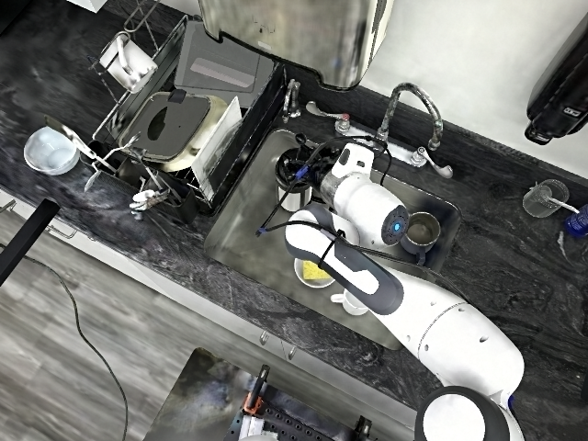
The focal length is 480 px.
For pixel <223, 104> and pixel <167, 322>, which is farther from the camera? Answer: From the camera's viewpoint, the farther of pixel <223, 104> and pixel <167, 322> is pixel <167, 322>.
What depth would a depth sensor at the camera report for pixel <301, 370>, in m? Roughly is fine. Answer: Pixel <301, 370> has a depth from the camera of 1.9 m.
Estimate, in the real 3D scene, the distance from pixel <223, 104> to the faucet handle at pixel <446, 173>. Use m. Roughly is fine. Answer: In the real scene, pixel <223, 104> and the faucet handle at pixel <446, 173> are separated by 0.5 m, point to point.
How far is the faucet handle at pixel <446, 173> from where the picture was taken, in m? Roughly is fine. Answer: The depth of the faucet handle at pixel <446, 173> is 1.1 m.
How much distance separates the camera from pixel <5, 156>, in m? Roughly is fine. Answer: The estimated depth of pixel <5, 156> from the camera is 1.2 m.
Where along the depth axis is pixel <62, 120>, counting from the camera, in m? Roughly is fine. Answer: From the viewpoint of this photo, pixel <62, 120> is 1.3 m away.
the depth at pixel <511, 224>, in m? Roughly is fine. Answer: Pixel <511, 224> lies at roughly 1.1 m from the camera.
